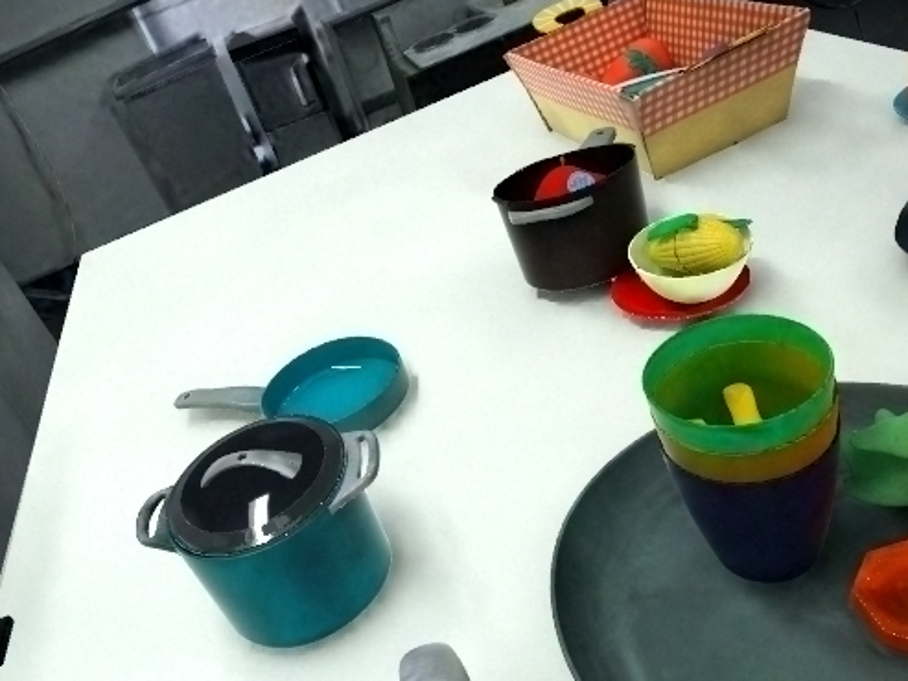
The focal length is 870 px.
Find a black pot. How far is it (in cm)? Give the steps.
Pixel: (616, 205)
Opposite edges: (510, 242), (642, 188)
Span in the image = sqrt((642 - 510)^2 + (242 - 188)^2) = 143 px
Actual span: about 10.6 cm
Depth = focal length * actual span / span in the image = 870 * 10.6 / 143 = 64.5 cm
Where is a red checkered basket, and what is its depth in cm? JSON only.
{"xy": [748, 91], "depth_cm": 77.5}
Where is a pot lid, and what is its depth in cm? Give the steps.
Pixel: (258, 507)
Opposite edges: (173, 535), (340, 435)
Span in the image = sqrt((340 - 173)^2 + (535 - 435)^2) = 195 px
Actual span: about 10.9 cm
Depth = focal length * actual span / span in the image = 870 * 10.9 / 195 = 48.6 cm
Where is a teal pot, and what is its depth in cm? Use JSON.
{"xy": [328, 558], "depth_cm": 47.2}
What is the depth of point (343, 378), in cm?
71.5
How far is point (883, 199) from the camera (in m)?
0.652
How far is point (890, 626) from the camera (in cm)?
36.9
